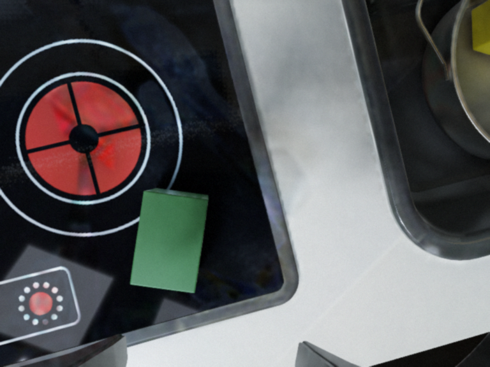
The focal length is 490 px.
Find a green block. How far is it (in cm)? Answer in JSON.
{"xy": [179, 216], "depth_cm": 19.7}
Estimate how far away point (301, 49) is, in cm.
24.4
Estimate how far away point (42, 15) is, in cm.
23.0
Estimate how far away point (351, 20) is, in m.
0.240
